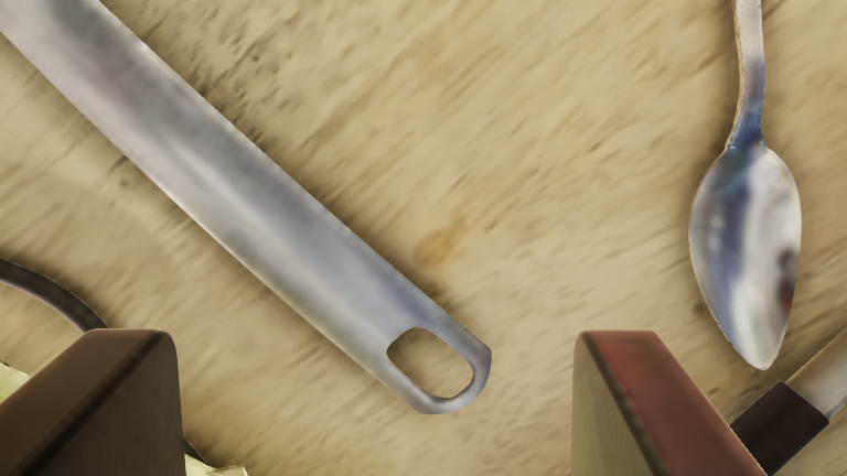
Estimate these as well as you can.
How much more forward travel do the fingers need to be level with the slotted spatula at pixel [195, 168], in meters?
0.083 meters.
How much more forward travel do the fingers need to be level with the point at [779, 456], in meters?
0.084 meters.
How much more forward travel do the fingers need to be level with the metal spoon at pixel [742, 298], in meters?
0.104 meters.
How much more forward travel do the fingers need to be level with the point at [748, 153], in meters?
0.102 meters.
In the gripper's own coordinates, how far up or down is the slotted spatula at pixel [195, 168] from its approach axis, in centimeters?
1.3 centimeters up.
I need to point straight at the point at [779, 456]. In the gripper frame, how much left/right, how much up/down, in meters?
0.082 meters right, 0.050 meters down.
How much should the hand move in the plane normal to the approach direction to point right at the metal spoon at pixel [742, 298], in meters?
0.079 meters right, 0.021 meters down.
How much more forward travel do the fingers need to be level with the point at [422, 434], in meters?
0.107 meters.
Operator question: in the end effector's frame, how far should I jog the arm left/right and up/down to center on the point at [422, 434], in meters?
0.005 meters right, 0.058 meters down.
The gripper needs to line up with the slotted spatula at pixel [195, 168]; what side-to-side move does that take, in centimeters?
4.0 centimeters left.
